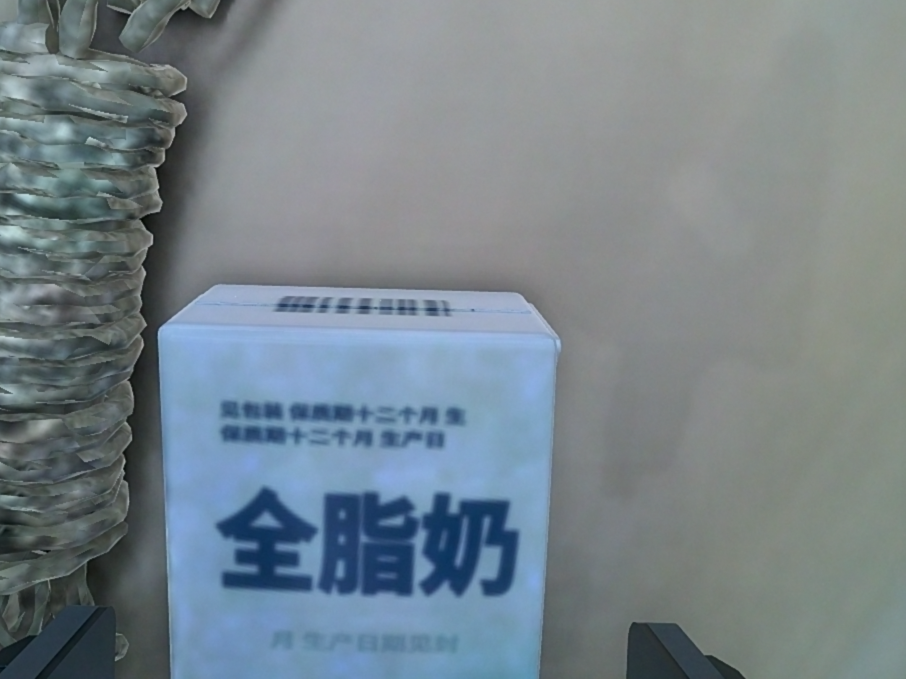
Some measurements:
Looking through the wrist camera, do I go up or down to face the spot at [161, 658] head-on? Answer in JSON.
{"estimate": "down"}
Give me the side offset to the spot at [161, 658], measured from the fingertips. Answer in metres. Answer in JSON. Use signs: + is right.
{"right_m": -0.048}
Camera distance of the spot at [161, 658] (metres)? Answer in JSON.
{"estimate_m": 0.183}
